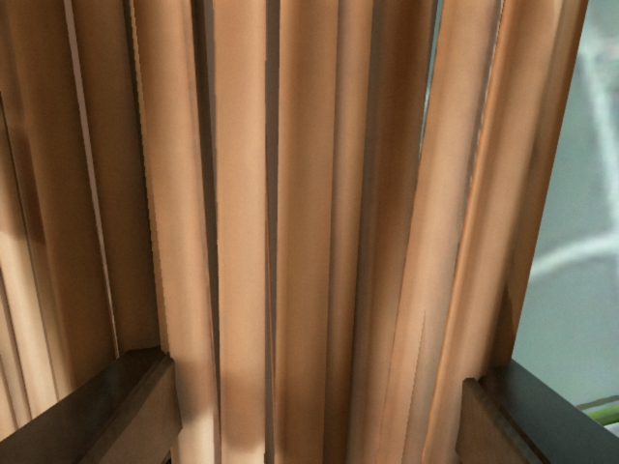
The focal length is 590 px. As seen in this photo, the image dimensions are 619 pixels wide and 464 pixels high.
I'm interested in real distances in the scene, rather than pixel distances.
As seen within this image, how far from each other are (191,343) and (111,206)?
0.017 m

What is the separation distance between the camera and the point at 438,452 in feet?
0.205

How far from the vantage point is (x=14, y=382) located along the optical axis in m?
0.098

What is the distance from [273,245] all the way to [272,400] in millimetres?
18

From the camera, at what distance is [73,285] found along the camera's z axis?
0.064 metres

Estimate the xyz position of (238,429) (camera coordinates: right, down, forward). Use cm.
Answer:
(-0.8, 2.2, 6.4)

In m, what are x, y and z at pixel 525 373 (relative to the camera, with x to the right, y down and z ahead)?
(0.023, 0.015, 0.062)

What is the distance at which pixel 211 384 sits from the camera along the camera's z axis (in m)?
0.067

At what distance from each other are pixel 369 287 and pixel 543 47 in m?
0.030

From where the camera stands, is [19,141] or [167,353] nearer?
[167,353]

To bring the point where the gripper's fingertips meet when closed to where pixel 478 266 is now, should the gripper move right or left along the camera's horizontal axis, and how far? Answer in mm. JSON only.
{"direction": "right", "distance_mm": 16}

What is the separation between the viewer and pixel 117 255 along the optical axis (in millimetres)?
65

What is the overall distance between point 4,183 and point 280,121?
0.175ft

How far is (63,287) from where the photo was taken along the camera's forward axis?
0.211 feet

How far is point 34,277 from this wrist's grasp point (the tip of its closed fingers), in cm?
4.7

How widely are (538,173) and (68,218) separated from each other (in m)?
0.049

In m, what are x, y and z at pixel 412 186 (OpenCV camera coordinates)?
(0.011, -0.005, 0.064)

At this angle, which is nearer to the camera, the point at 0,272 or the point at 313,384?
the point at 313,384

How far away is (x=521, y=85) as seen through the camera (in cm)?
5.4

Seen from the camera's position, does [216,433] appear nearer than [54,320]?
Yes

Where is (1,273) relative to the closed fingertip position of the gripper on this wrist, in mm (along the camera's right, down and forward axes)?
(-51, -11, 15)

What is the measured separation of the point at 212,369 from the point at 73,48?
63mm

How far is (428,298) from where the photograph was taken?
0.212ft

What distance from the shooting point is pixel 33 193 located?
0.090m
